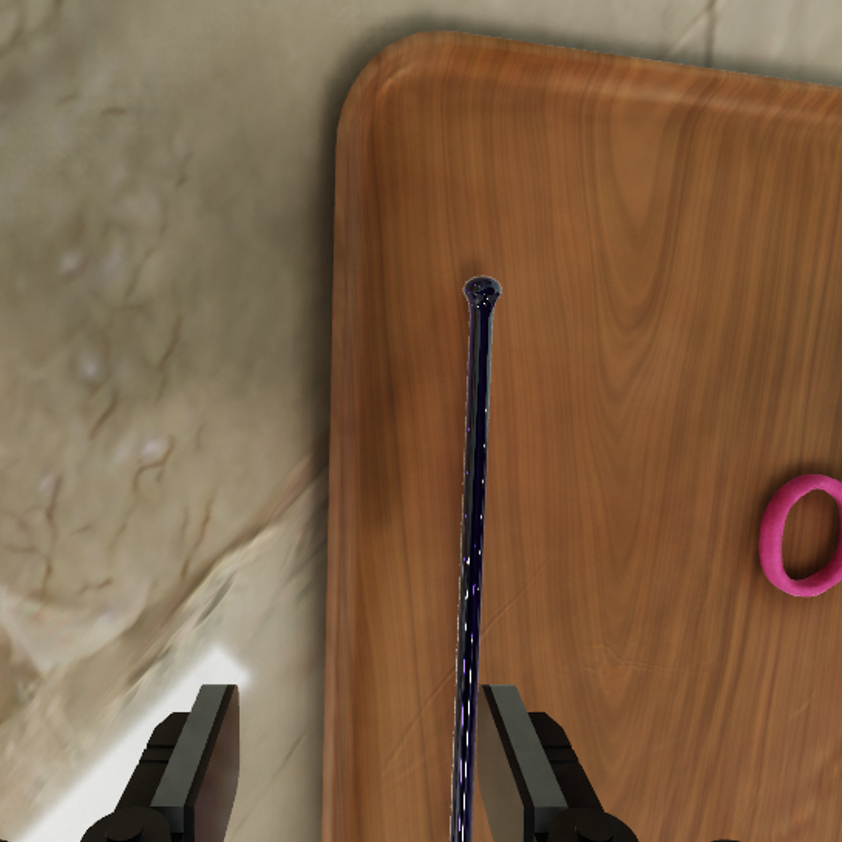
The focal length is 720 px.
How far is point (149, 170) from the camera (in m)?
0.172
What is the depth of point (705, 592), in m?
0.232
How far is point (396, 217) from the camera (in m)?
0.189
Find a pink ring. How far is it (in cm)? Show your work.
Location: (836, 564)
Edges: (810, 474), (810, 595)
Size in the image = 595 - 474 = 121 px
Real size ~ 4.0 cm
Distance = focal length * real size / size in the image = 720 * 4.0 / 121 = 23.8 cm
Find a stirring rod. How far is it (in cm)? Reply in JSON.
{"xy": [462, 776], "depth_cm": 19.9}
